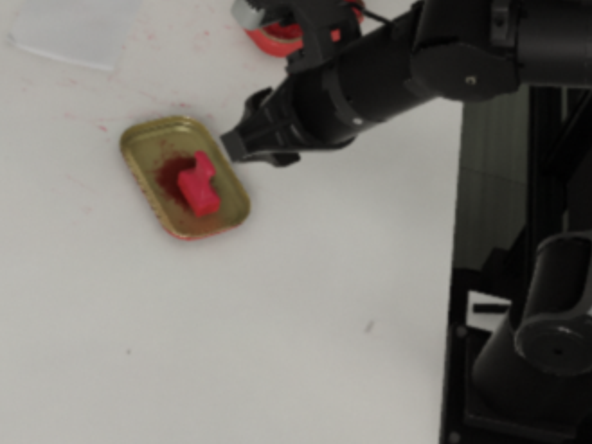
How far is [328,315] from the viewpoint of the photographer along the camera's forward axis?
2.940ft

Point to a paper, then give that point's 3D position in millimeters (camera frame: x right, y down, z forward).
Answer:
[78, 31], at (-211, -185, 1035)

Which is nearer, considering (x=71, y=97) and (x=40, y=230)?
(x=40, y=230)

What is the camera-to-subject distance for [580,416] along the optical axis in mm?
821

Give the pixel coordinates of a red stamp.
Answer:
[204, 202]

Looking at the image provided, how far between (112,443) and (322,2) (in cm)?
36.1

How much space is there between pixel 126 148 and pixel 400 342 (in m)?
0.304

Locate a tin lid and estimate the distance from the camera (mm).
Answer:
[166,137], 976 mm

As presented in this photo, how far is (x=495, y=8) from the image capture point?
23.13 inches

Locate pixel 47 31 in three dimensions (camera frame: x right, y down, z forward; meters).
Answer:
(-0.238, -0.183, 1.026)

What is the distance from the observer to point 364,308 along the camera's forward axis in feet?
2.980

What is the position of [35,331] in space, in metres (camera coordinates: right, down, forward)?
(-0.204, 0.086, 0.831)

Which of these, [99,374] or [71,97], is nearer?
[99,374]

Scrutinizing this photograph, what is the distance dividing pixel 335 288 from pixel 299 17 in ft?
0.978

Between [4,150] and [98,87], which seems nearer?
[4,150]

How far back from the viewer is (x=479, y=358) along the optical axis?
838 millimetres

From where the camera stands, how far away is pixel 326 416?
2.746 feet

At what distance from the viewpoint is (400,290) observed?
0.928 meters

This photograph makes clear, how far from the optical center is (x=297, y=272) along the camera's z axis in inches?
36.10
